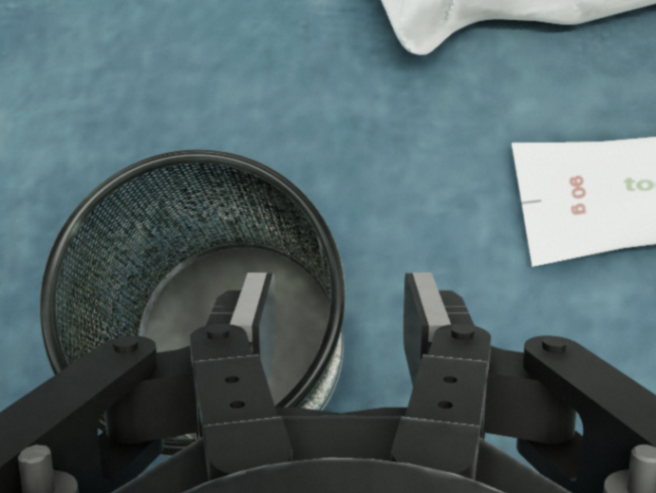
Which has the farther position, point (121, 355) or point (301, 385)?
point (301, 385)

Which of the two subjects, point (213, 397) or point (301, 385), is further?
point (301, 385)

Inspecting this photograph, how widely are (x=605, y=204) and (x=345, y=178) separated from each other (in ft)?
0.354

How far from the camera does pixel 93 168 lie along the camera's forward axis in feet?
1.147

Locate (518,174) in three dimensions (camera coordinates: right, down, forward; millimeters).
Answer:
(81, -31, 340)

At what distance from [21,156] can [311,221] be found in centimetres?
17.5

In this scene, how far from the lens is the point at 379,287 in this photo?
332mm

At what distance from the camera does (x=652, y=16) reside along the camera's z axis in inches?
14.35

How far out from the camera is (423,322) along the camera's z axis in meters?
0.181

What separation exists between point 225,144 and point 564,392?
9.00 inches

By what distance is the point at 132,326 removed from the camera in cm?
31.1

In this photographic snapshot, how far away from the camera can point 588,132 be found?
0.349m

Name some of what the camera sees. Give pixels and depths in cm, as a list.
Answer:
- white tube (629,189): 32.6 cm
- black pen cup (312,315): 32.4 cm

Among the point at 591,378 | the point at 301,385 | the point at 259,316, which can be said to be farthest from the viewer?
the point at 301,385

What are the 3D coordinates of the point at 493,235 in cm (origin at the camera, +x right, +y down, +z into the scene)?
(6.9, -0.5, 33.7)

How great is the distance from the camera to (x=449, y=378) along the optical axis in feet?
0.472

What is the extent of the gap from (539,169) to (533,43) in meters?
0.064

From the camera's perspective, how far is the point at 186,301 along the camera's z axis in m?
0.327
